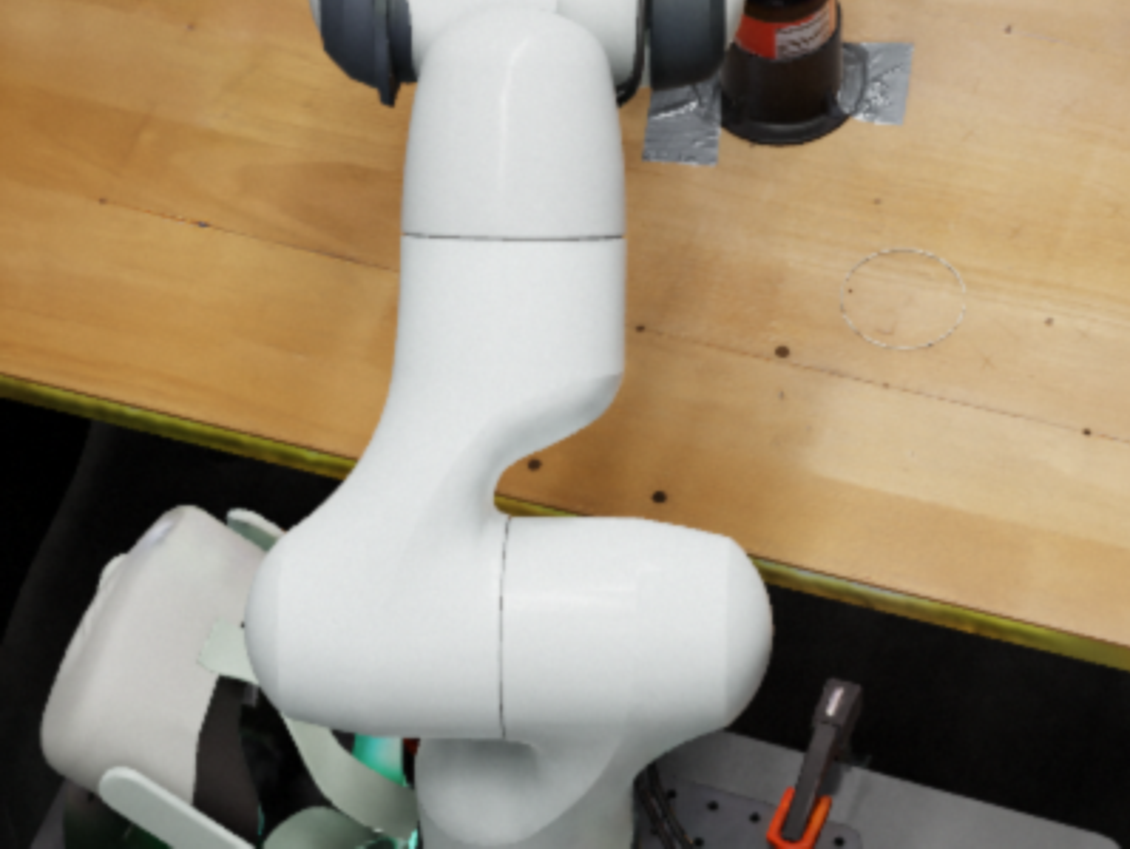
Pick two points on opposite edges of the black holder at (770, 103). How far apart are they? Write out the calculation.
Actual size ≈ 8.1 cm
Edge pixels: (721, 93), (842, 65)
Size in the image = √((842 − 721)² + (93 − 65)²) = 124 px
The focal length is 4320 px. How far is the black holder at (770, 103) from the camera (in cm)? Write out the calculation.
Depth = focal length × actual size ÷ size in the image = 4320 × 8.1 ÷ 124 = 282.2 cm
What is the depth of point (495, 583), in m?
2.07
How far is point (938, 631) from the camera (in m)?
3.58
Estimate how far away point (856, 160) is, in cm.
278.0
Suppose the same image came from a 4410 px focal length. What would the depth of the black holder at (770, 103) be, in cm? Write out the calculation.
Depth = focal length × actual size ÷ size in the image = 4410 × 8.1 ÷ 124 = 288.1 cm
